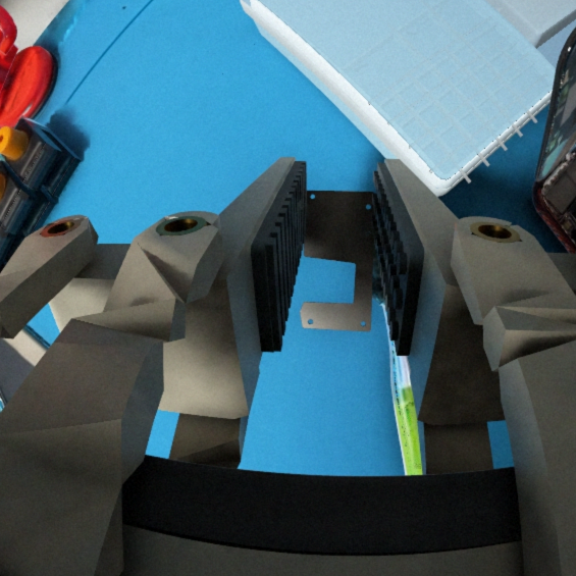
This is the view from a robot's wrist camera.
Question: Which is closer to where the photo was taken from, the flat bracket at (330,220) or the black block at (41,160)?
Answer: Comparing the flat bracket at (330,220) with the black block at (41,160), the nearer to the camera is the flat bracket.

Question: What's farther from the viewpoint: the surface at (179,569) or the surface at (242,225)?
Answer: Of the surface at (179,569) and the surface at (242,225), the one farther from the camera is the surface at (242,225).

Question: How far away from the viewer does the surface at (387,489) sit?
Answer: The estimated depth of the surface at (387,489) from the camera is 0.8 inches.

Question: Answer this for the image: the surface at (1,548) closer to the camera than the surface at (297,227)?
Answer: Yes

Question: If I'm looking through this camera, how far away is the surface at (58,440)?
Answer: The surface at (58,440) sits 0.7 inches from the camera.

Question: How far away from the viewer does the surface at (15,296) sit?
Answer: The surface at (15,296) has a depth from the camera of 1.3 inches.

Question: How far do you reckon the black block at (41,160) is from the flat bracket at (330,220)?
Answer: A string stretched from the black block at (41,160) to the flat bracket at (330,220) would measure 5.5 inches.

